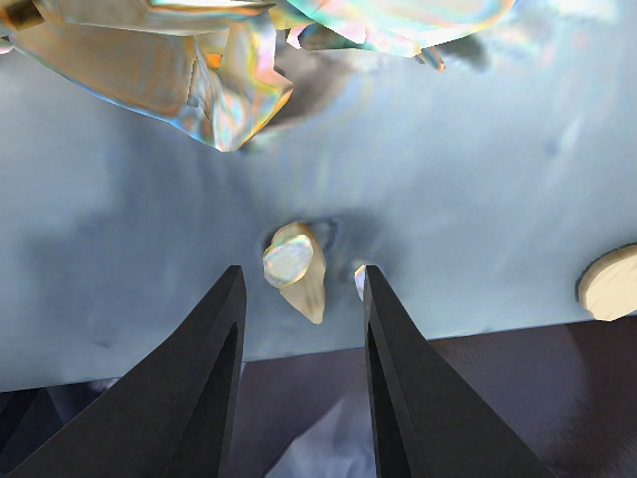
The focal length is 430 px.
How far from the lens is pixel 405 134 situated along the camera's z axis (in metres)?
0.104

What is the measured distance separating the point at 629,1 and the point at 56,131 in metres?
0.130

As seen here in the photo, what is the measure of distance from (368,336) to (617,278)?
0.078 meters

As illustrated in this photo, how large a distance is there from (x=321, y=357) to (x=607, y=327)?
30.9cm

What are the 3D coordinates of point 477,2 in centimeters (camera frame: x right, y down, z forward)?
(2.8, -4.1, 7.3)

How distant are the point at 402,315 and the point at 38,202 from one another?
99mm

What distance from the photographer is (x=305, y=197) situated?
4.50 inches

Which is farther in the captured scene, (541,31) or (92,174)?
(92,174)

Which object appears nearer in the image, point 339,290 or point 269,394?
point 339,290

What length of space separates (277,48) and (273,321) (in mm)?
85

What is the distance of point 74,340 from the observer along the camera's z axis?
0.148 metres

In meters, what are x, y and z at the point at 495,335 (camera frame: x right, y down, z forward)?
(0.200, 0.109, 0.480)

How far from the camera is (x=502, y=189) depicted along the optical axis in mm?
112

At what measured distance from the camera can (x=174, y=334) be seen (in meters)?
0.087

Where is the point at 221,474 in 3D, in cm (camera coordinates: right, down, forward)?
(-2.3, 5.6, 10.2)

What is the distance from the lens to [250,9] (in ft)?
0.237

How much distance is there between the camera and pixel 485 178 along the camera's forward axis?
0.363ft

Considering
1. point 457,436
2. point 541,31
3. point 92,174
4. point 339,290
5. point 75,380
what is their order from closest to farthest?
1. point 457,436
2. point 541,31
3. point 92,174
4. point 339,290
5. point 75,380

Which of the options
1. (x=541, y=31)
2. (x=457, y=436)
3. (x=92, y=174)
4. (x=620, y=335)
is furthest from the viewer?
(x=620, y=335)

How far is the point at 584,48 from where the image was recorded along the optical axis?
92mm

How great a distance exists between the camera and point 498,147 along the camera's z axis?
4.15 inches

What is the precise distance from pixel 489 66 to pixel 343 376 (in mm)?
365

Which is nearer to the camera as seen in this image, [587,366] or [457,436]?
[457,436]
